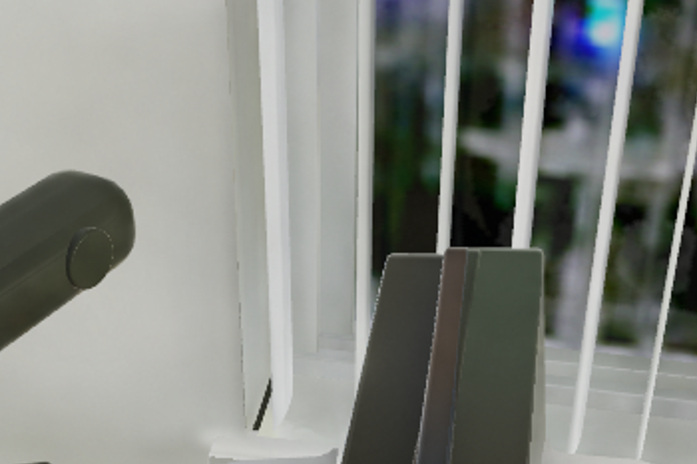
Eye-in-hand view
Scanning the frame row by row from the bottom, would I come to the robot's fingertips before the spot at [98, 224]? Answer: Yes.
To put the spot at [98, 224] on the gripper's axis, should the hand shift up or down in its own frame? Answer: Down.
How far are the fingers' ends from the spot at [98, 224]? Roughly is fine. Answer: 30 centimeters.
